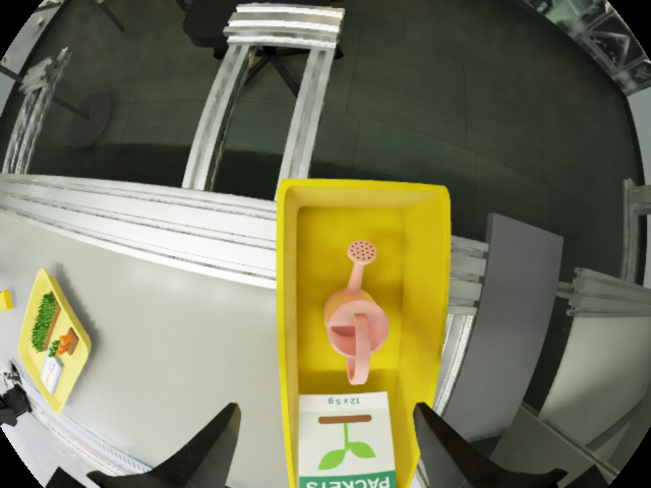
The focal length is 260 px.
| lateral gap from the fingertips to the toy carrots | left 15 in |
| fingertip-to-watering can lateral offset | right 1 in |
| the toy turf lateral position vs fingertips | left 16 in |
| point (168, 193) left or right of hand | left |
| EE-frame delta to point (455, 266) | right 6 in, then up 0 in, then forward 7 in |
| gripper advance to level with the toy turf | 4 in |
| distance, fingertips to point (303, 466) | 5 in |
